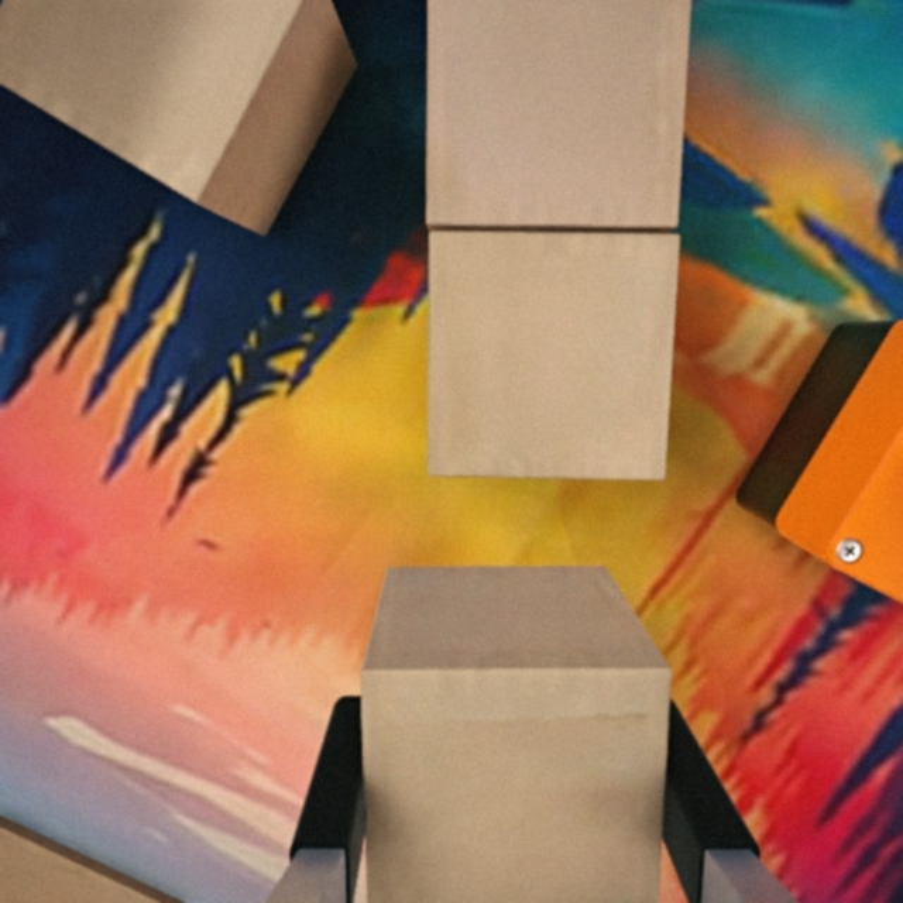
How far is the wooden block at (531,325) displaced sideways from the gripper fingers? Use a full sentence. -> The lateral shift required before the jaws line up with the wooden block at (531,325) is 0.7 centimetres right.
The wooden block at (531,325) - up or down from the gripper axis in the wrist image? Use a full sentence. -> In image space, the end effector points at the wooden block at (531,325) after moving up.
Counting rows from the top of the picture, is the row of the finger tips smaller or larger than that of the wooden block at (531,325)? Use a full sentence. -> The row number is larger for the finger tips.
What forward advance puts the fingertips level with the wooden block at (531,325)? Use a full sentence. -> In the pointing direction, the distance still to close between the jaws and the wooden block at (531,325) is 2.0 centimetres.
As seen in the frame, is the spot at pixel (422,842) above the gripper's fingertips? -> No.
